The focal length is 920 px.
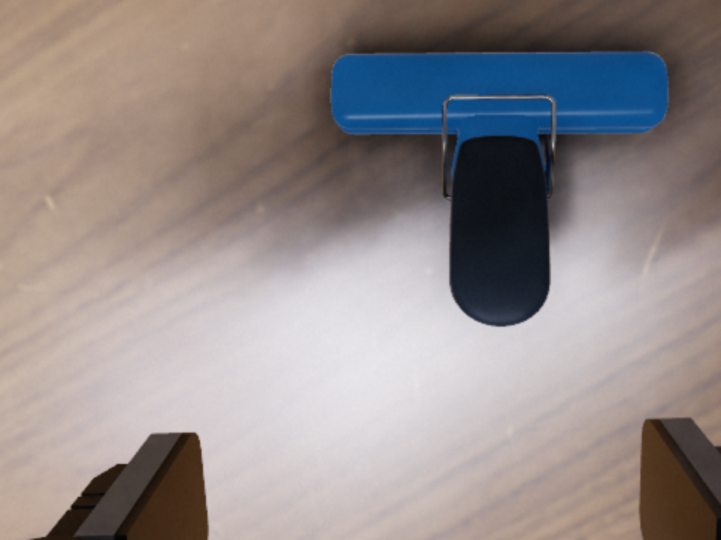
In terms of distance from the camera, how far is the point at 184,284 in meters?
0.24

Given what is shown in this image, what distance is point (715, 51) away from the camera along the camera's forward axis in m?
0.22

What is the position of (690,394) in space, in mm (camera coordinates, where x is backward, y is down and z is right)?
(-233, 32, 85)

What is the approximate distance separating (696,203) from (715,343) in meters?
0.04

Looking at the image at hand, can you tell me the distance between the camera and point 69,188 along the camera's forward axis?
0.777ft

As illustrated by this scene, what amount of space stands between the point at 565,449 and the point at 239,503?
0.09 meters

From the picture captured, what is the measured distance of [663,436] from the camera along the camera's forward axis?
0.13m

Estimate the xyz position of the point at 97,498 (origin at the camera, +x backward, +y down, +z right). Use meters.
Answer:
(-0.133, 0.033, -0.038)

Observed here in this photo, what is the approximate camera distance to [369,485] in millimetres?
246

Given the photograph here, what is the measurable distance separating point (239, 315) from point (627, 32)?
4.66 inches

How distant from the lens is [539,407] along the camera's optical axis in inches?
9.35

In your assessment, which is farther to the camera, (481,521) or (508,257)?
(481,521)

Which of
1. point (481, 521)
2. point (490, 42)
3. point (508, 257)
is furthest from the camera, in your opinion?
point (481, 521)

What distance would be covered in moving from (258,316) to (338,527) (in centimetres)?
6.2

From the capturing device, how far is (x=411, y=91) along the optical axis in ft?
0.69

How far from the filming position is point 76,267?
24.1cm

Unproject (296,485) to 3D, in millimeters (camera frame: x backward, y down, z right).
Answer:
(-248, 58, -17)

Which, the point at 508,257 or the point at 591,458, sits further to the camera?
the point at 591,458

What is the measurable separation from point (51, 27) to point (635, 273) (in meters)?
0.15

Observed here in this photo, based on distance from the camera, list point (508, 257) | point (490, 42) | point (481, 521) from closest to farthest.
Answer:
point (508, 257)
point (490, 42)
point (481, 521)

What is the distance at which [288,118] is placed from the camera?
22.8 cm

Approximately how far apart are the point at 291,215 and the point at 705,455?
131 millimetres

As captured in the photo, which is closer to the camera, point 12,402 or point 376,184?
point 376,184
